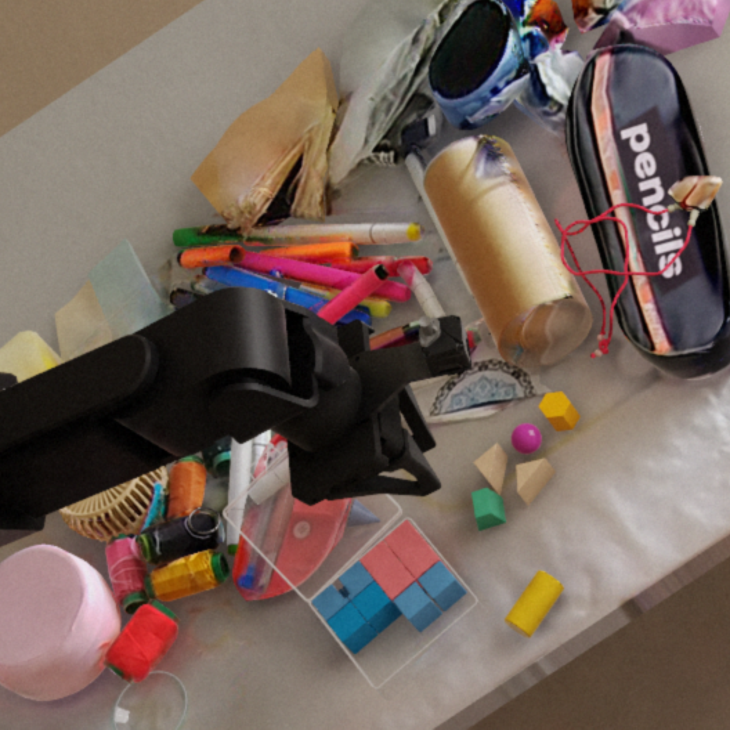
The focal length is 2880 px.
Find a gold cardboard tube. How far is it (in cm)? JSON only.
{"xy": [538, 302], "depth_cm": 184.7}
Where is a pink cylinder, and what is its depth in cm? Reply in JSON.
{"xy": [32, 636], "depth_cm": 187.6}
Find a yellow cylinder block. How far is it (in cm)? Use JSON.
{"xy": [535, 596], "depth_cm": 178.5}
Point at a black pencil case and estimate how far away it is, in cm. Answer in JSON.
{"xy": [644, 98], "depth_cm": 191.4}
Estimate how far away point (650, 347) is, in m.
1.81
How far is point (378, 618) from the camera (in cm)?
182.5
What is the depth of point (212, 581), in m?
1.89
